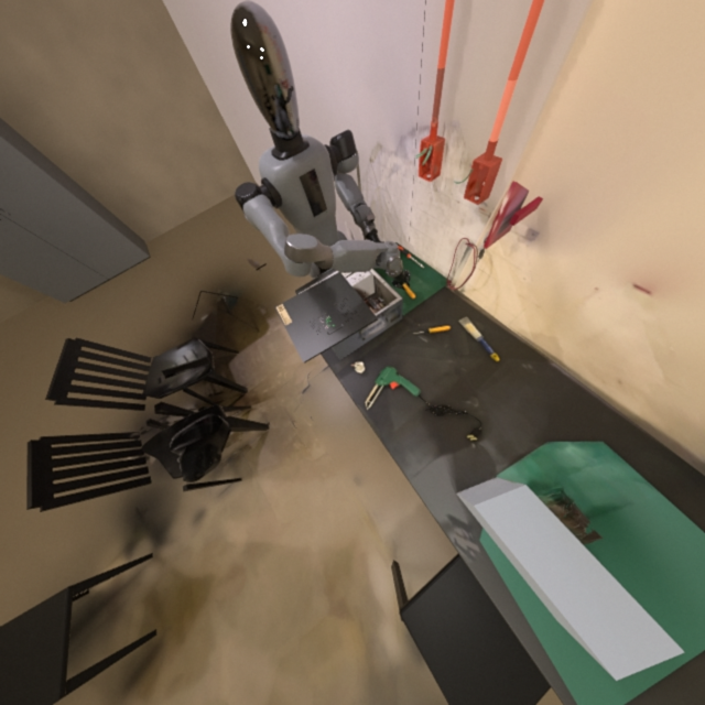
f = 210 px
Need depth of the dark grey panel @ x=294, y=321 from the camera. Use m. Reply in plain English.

I'd say 0.949 m.

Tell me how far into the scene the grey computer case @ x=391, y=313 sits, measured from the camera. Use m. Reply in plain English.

That's 0.958 m.

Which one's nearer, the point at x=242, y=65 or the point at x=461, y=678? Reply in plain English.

The point at x=242, y=65 is nearer.

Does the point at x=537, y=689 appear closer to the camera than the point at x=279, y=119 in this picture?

Nope

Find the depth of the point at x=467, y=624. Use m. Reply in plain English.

That's 0.865 m.

